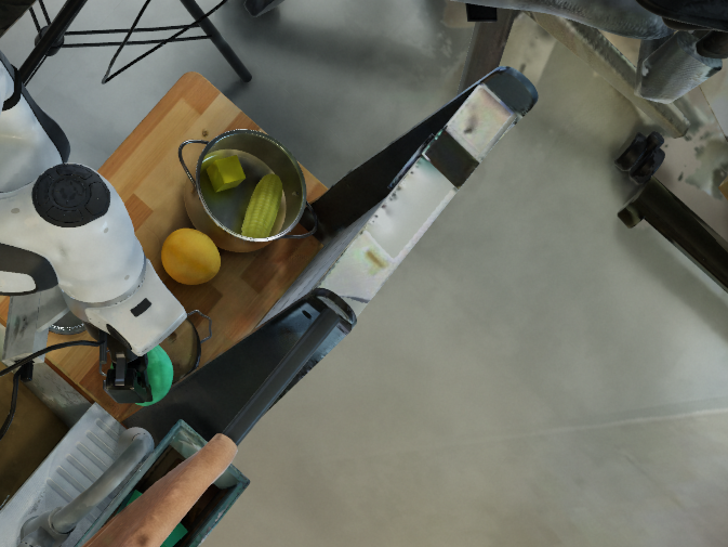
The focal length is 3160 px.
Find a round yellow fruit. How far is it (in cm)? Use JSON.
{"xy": [187, 245], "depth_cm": 350.6}
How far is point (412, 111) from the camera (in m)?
4.44
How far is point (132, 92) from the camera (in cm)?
424.9
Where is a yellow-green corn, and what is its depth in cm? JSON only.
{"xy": [270, 195], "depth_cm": 359.8}
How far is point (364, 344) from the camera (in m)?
4.30
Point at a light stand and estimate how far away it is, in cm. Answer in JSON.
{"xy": [51, 46], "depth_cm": 407.4}
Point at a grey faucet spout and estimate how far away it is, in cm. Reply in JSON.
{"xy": [133, 446], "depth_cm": 323.9}
